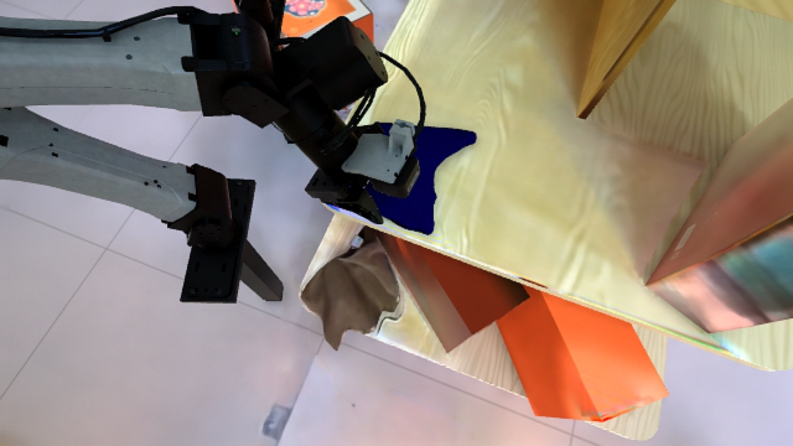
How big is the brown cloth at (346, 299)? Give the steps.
True size ≈ 19.4 cm
Endpoints: (322, 322), (389, 259)
Size in pixels = √((389 − 322)² + (322 − 259)²) = 92 px
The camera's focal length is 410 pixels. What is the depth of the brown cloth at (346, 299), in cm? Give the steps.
Depth = focal length × true size / size in pixels = 410 × 19.4 / 92 = 86.5 cm
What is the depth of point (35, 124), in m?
0.377
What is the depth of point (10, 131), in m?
0.356
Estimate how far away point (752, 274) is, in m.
0.423
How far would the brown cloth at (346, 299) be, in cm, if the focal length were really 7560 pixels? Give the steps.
Depth = focal length × true size / size in pixels = 7560 × 19.4 / 92 = 1594.2 cm
